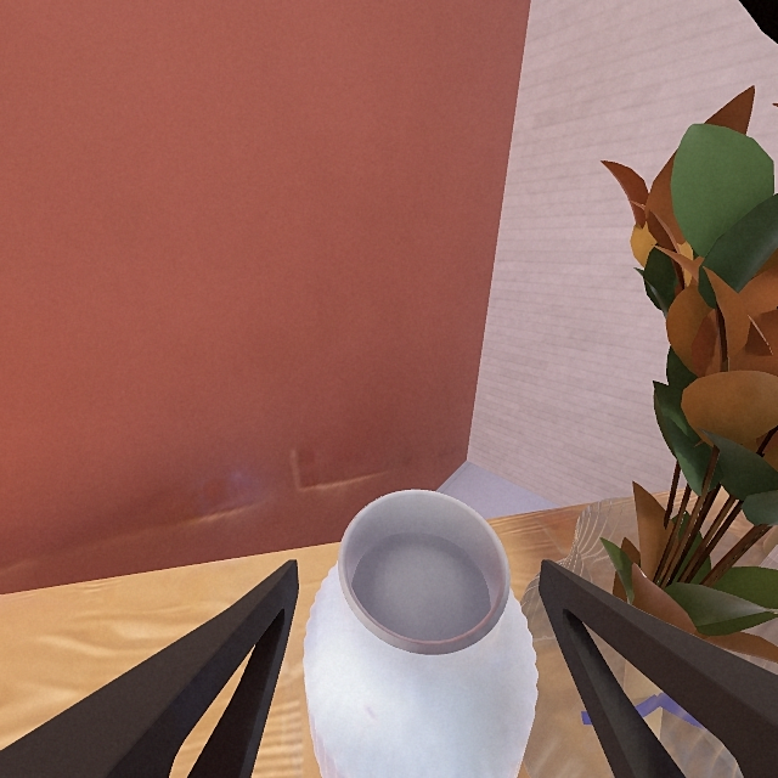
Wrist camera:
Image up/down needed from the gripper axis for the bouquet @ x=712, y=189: up
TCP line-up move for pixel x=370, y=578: 2.2 centimetres to the left and 4.9 centimetres down
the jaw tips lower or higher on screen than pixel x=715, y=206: lower
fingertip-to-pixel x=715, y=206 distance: 15.7 centimetres
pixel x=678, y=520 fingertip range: 14.2 centimetres
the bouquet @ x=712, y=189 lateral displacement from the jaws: 9.2 centimetres to the right
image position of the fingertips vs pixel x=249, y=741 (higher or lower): higher
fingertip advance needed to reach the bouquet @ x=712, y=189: 1.1 centimetres
